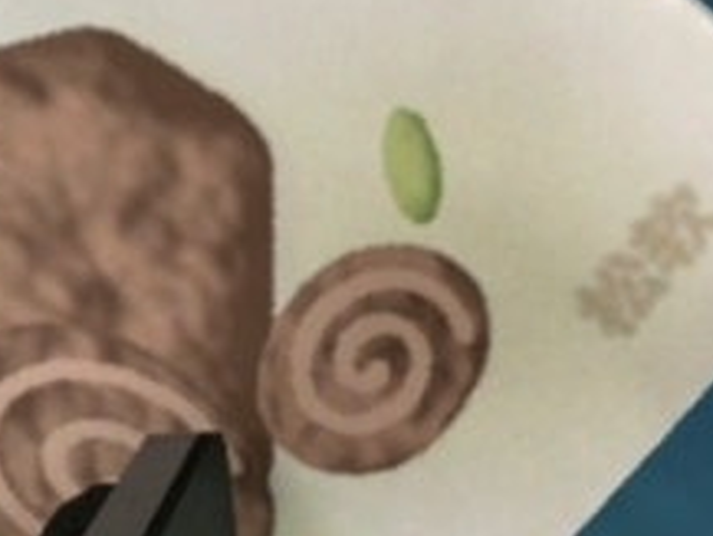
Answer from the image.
**I want to know how far the point at (474,432) is from the camera. Give it in mm. Just the number.**
158

**Estimate the distance from the camera to the point at (133,300). Give it in mm. Just the number.**
159

**Looking at this photo, what's the depth of the point at (504,330), in mm? Just the number.**
155

